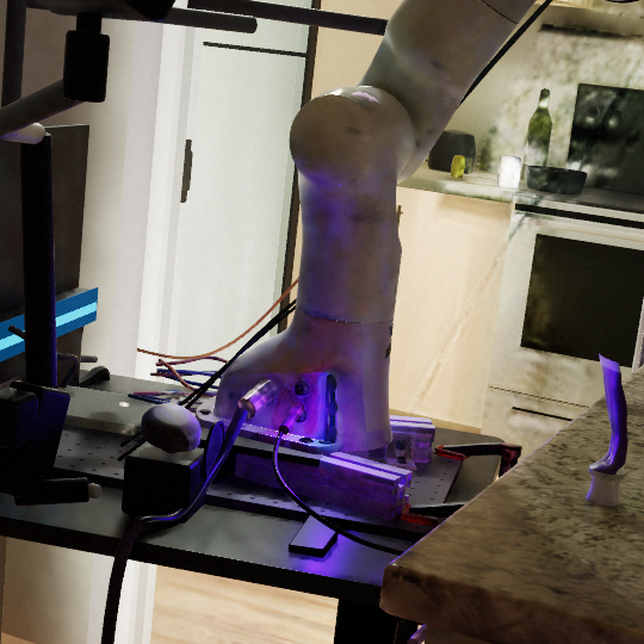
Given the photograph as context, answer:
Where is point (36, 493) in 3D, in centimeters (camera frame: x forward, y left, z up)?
(129.6, 27.4, -16.4)

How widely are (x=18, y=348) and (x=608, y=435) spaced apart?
666mm

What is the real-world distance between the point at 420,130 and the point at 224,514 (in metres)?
0.46

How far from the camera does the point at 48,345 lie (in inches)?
50.75

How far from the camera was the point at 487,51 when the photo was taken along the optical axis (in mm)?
1388

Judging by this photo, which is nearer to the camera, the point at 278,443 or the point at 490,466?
the point at 278,443

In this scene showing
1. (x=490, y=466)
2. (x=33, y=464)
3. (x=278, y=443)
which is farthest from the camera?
(x=490, y=466)

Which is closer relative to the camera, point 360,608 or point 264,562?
point 264,562

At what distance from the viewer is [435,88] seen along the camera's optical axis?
1421mm

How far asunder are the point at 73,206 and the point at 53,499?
0.51 meters

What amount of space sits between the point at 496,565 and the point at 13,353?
0.72 metres

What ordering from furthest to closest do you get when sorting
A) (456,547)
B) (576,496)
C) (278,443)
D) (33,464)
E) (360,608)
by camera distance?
(360,608) > (278,443) > (33,464) > (576,496) > (456,547)

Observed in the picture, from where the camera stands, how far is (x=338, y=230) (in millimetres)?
1422

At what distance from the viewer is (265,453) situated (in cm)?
143.8

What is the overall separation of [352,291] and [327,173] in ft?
0.48

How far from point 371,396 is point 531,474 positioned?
0.27m

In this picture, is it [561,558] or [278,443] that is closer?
[561,558]

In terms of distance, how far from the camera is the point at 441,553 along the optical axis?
3.370 feet

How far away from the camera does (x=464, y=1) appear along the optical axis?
135.2cm

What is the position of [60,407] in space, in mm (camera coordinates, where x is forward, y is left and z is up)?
(1313, 254, -83)

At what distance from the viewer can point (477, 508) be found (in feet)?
3.75

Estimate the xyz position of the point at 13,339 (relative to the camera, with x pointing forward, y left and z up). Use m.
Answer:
(1.521, 0.347, -0.019)

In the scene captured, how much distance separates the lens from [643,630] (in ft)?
3.03
